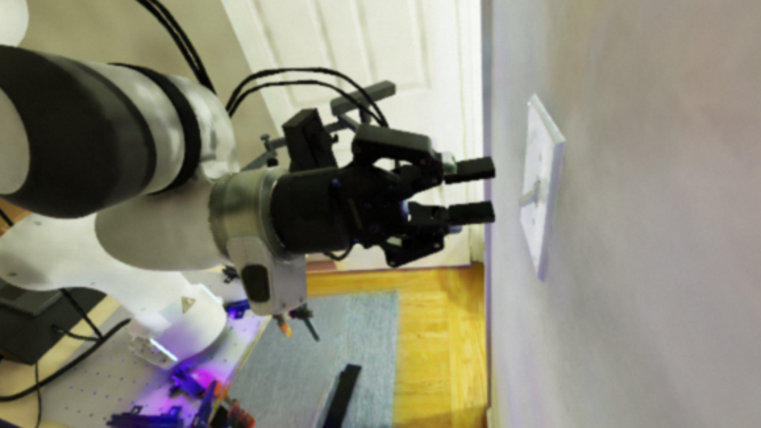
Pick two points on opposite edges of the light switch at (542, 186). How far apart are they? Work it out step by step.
Actual size ≈ 12.6 cm
Edges: (536, 275), (547, 114)
Apparent size = √((547 − 536)² + (275 − 114)²) = 161 px
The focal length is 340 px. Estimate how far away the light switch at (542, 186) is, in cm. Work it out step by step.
Distance = focal length × actual size ÷ apparent size = 340 × 12.6 ÷ 161 = 26.6 cm
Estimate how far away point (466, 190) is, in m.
1.60
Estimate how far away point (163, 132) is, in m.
0.24
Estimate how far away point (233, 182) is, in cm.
28.0
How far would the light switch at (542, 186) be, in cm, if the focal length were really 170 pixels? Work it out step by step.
Distance = focal length × actual size ÷ apparent size = 170 × 12.6 ÷ 161 = 13.3 cm
